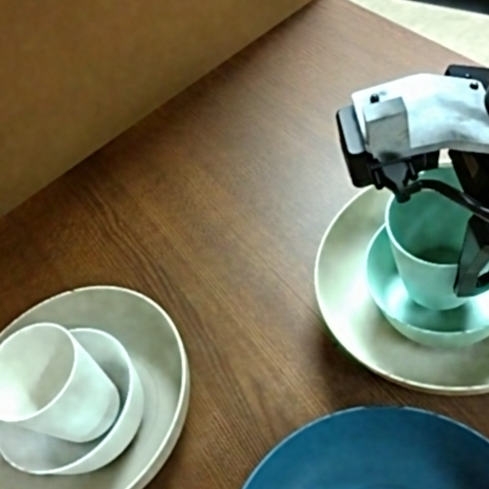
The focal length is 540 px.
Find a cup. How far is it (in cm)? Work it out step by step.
Position in the image: (83, 396)
Opposite edges: (37, 431), (69, 332)
Size in the image = sqrt((69 - 37)^2 + (431 - 332)^2) = 104 px
Actual size: about 7.4 cm
Depth = focal length * actual size / size in the image = 540 * 7.4 / 104 = 38.4 cm
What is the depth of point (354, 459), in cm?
38.3
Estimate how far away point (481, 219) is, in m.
0.275
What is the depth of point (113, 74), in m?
0.597
